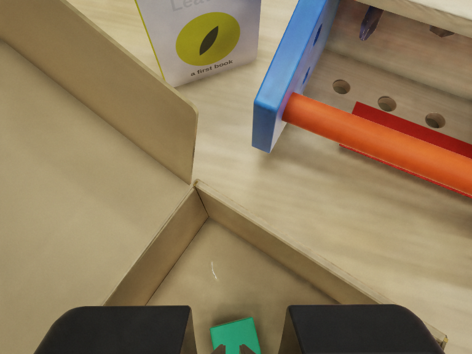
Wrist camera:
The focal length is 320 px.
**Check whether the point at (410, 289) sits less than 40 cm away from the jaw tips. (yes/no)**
Yes

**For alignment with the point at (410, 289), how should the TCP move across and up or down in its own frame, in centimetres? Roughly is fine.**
13 cm to the right, then 3 cm down

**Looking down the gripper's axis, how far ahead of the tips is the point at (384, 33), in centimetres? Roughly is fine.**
Approx. 17 cm

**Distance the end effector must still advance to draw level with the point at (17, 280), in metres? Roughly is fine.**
Approx. 0.02 m

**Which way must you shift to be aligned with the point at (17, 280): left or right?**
Left

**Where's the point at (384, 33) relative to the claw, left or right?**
Right

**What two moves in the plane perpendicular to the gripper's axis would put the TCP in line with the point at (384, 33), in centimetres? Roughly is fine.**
12 cm to the right, then 14 cm up

